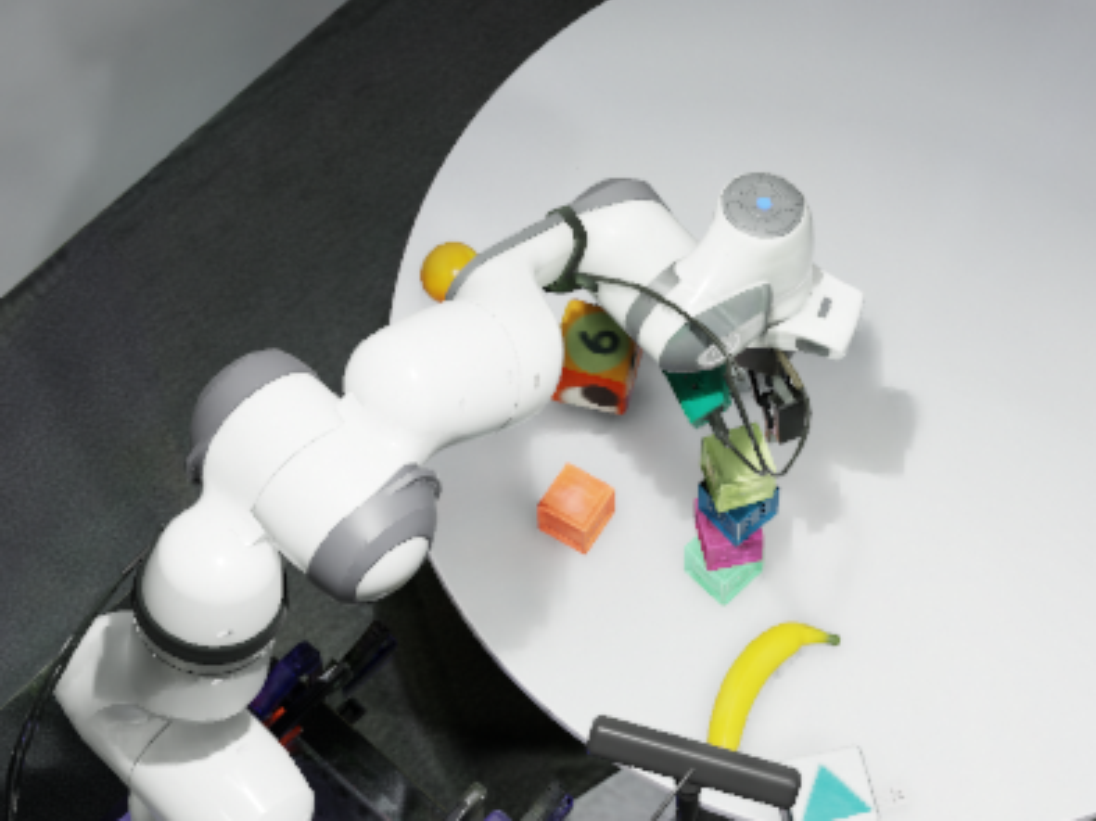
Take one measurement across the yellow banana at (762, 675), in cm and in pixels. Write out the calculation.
Real size ≈ 14.4 cm
Opposite edges: (706, 733), (811, 626)
Size in pixels = √((811 - 706)² + (733 - 626)²) = 150 px
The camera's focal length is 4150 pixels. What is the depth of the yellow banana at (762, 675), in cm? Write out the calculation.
Distance from the camera = focal length × real size / size in pixels = 4150 × 14.4 / 150 = 398.4 cm
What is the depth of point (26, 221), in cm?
472.7
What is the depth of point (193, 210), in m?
4.883
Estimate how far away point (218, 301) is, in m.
4.828
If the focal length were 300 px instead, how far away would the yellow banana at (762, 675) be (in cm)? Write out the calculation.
Distance from the camera = focal length × real size / size in pixels = 300 × 14.4 / 150 = 28.8 cm
